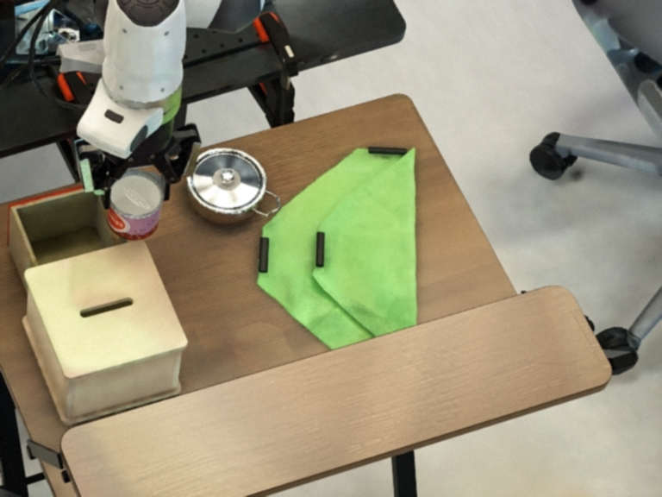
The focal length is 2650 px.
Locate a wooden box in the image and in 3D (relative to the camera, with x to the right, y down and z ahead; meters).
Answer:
[73, 257], at (-0.299, 0.011, 3.076)

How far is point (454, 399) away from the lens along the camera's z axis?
3004 millimetres

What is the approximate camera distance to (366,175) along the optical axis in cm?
332.3

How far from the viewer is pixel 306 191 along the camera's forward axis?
329.8 cm

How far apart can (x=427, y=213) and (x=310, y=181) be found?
15.1 cm

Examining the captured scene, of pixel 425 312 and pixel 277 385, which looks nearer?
pixel 277 385

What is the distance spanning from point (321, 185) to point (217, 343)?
0.27 m

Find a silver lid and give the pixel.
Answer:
(239,186)

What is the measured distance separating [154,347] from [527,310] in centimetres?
43.6

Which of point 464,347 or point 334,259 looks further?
point 334,259

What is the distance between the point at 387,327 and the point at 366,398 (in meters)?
0.22

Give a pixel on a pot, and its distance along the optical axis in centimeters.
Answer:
(203, 210), 324.4 centimeters

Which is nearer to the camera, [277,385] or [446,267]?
[277,385]

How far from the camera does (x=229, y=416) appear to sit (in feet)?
9.70

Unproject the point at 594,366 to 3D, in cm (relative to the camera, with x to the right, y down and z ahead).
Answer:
(30.4, 13.6, 305.2)

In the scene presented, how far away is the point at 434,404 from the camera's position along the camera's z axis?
3.00 meters

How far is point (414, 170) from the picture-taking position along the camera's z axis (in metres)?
3.34

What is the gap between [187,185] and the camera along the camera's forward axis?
10.640ft

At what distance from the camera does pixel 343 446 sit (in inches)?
116.22

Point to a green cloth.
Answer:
(332, 280)

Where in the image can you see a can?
(143, 231)

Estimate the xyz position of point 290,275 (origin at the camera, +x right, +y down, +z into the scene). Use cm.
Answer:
(-4.9, 3.3, 322.4)
